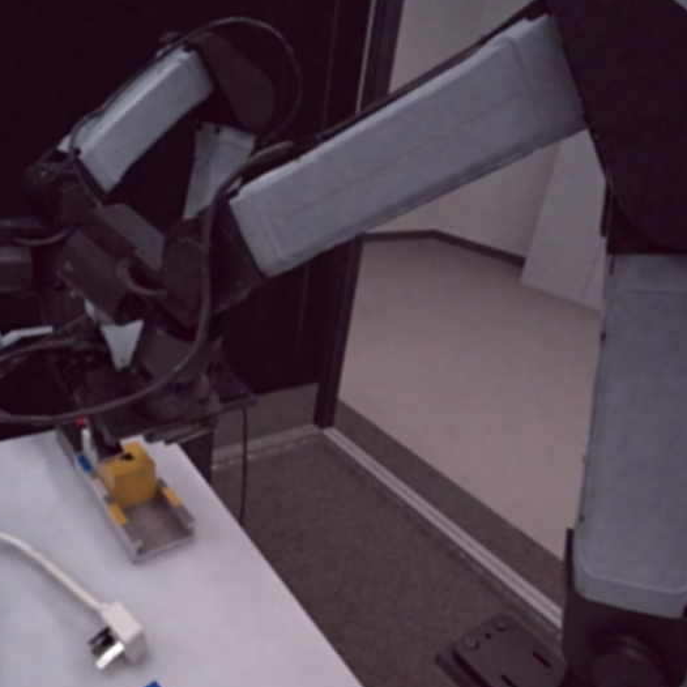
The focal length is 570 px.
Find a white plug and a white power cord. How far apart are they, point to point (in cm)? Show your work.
White plug: pixel (123, 624), depth ~ 41.6 cm
White power cord: pixel (11, 538), depth ~ 50.0 cm
Difference in the image plane ~ 12.7 cm
Depth difference = 50.0 - 41.6 = 8.4 cm
Distance = sqrt(difference in the image plane**2 + depth difference**2) = sqrt(12.7**2 + 8.4**2) = 15.2 cm
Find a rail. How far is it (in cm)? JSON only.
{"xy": [145, 538], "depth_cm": 53.4}
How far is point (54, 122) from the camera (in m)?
1.36
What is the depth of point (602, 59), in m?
0.22
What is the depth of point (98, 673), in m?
0.42
